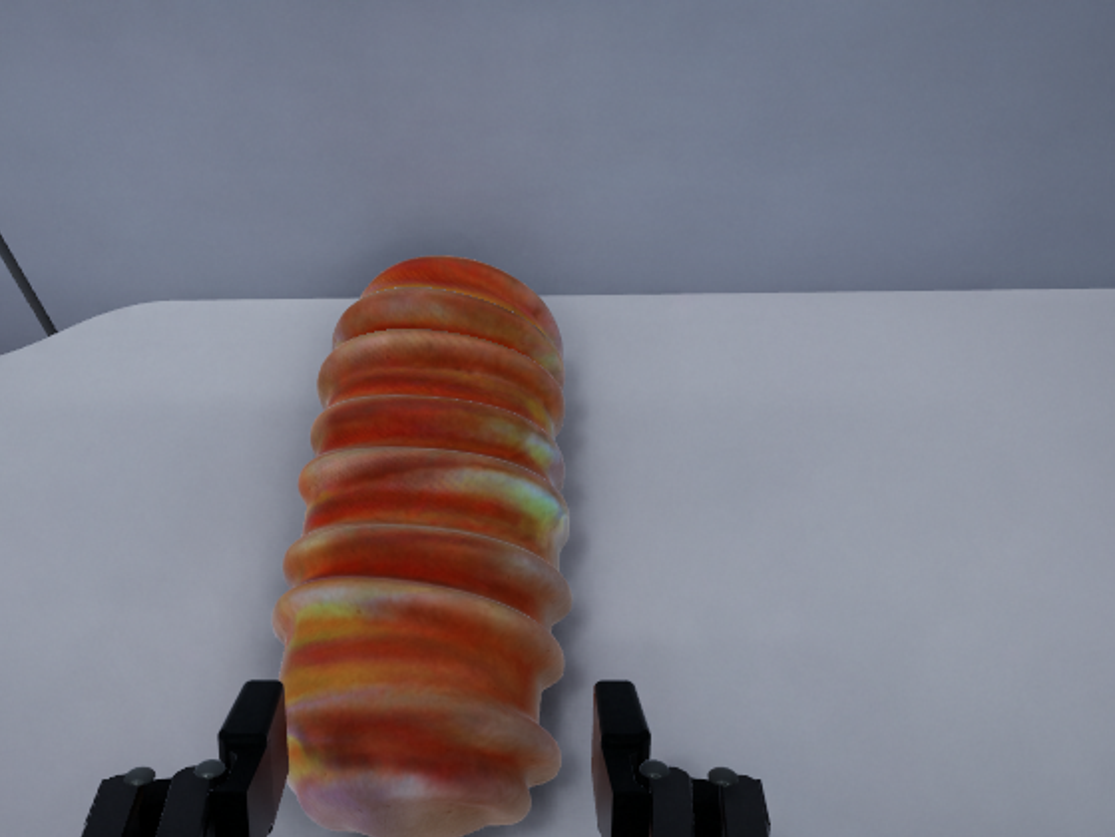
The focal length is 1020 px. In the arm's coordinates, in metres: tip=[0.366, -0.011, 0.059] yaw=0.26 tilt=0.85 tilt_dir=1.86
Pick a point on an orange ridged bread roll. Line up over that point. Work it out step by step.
Orange ridged bread roll: pixel (381, 608)
Where the gripper would land: (449, 774)
Error right in the picture ≈ -0.015 m
Error up in the picture ≈ 0.034 m
Picture right, in the arm's axes = (cos(yaw), sin(yaw)) = (cos(0.26), sin(0.26)) = (0.966, 0.257)
Picture up, in the arm's axes = (-sin(yaw), cos(yaw)) = (-0.257, 0.966)
Move = error right · picture right + error up · picture up = -0.015 · (0.966, 0.257) + 0.034 · (-0.257, 0.966) = (-0.023, 0.029) m
Goal = tip + move = (0.366, -0.011) + (-0.023, 0.029) = (0.343, 0.018) m
Distance to move = √((-0.023)² + 0.029²) = 0.037 m
Lined up to begin with (within 0.02 m)? 0.037 ≥ 0.02, so no
